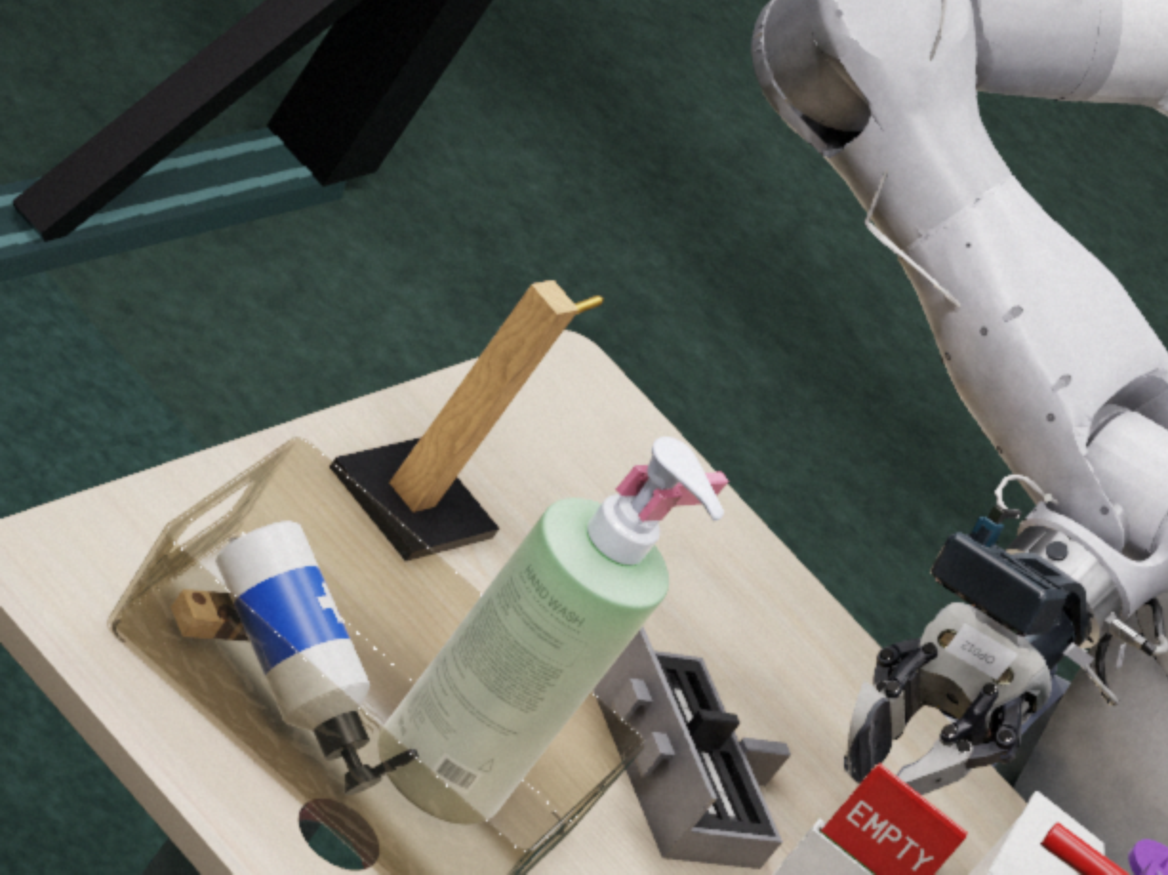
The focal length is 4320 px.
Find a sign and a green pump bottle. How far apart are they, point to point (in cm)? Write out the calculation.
Sign: pixel (886, 832), depth ≈ 225.6 cm
Green pump bottle: pixel (526, 687), depth ≈ 228.2 cm
Offset in the image plane ≈ 20.3 cm
Depth offset = 228.2 - 225.6 = 2.6 cm
Distance = √(offset in the image plane² + depth offset²) = √(20.3² + 2.6²) = 20.5 cm
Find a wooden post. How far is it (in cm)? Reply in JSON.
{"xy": [418, 504], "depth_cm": 251.5}
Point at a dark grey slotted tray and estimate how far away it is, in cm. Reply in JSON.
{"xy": [704, 731], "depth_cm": 247.0}
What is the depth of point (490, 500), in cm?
258.7
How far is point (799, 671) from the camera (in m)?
2.636
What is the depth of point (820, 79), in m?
2.482
